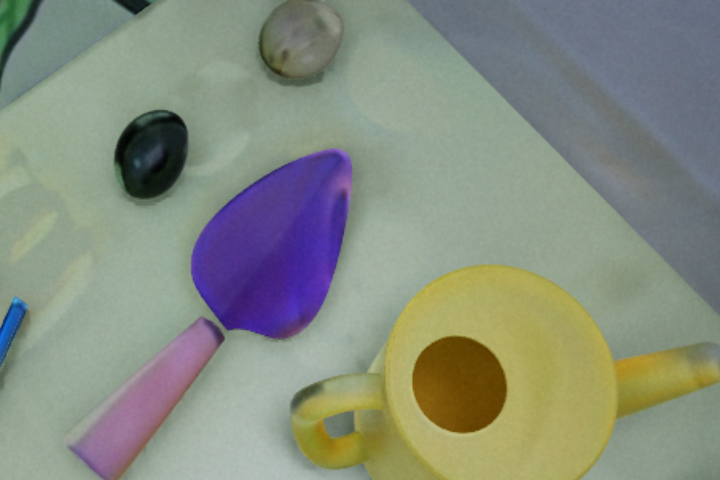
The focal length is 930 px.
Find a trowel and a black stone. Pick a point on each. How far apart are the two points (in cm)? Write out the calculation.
Trowel: at (263, 291), depth ≈ 49.7 cm
Black stone: at (150, 177), depth ≈ 49.4 cm
Offset in the image plane ≈ 8.5 cm
Depth offset = 49.7 − 49.4 = 0.3 cm
Straight-line distance = √(offset in the image plane² + depth offset²) = √(8.5² + 0.3²) = 8.5 cm
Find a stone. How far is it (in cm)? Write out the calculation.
Position in the image: (313, 43)
Edge pixels: (258, 39), (342, 39)
Span in pixels = 342 − 258 = 84 px
True span ≈ 4.8 cm
Depth = focal length × true span ÷ span in pixels = 930 × 4.8 ÷ 84 = 53.1 cm
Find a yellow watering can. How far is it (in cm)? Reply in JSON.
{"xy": [532, 424], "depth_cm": 36.9}
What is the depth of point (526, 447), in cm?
36.7
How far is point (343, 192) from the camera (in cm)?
50.9
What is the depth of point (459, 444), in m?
0.366
